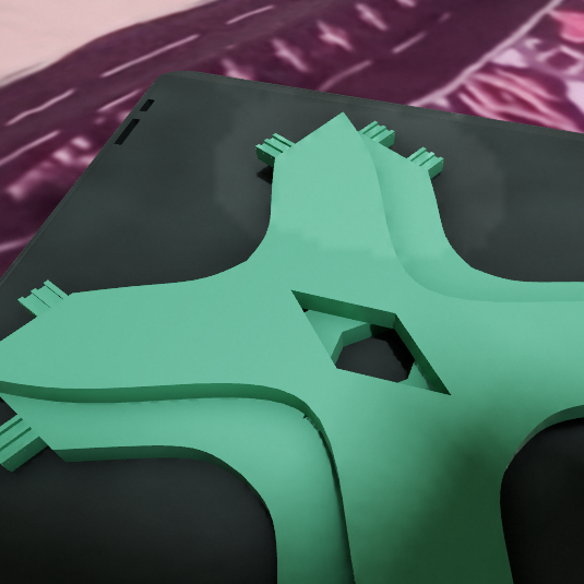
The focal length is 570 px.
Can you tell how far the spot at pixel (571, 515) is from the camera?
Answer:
~0.107 metres
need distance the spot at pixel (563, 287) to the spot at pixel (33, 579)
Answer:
~0.139 metres
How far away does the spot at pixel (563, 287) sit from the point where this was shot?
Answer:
~0.144 metres
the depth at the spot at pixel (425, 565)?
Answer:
~0.094 metres
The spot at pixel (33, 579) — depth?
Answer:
~0.114 metres
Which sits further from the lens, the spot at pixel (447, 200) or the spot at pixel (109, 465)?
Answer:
the spot at pixel (447, 200)
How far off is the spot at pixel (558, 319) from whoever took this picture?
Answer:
~0.129 metres
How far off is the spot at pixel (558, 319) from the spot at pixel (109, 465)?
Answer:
~0.108 metres
